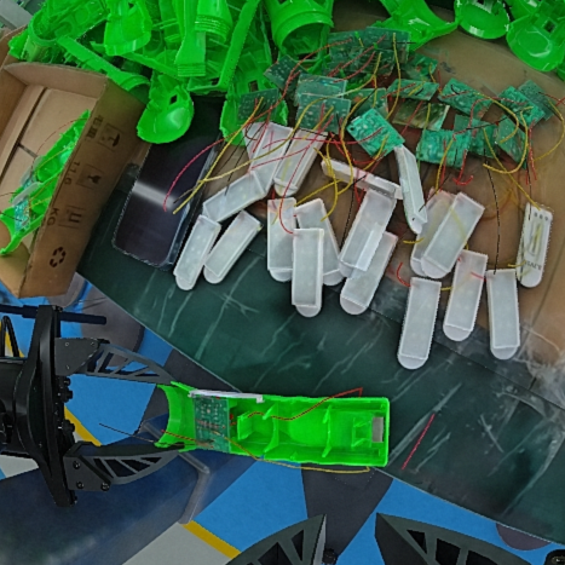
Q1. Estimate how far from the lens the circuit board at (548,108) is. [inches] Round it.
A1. Approx. 7 inches

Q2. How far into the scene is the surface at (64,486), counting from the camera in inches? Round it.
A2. Approx. 7 inches

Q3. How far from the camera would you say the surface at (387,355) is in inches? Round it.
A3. Approx. 8 inches

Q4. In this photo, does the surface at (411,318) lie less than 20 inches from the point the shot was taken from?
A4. Yep

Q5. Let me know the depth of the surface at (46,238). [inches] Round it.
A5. Approx. 9 inches

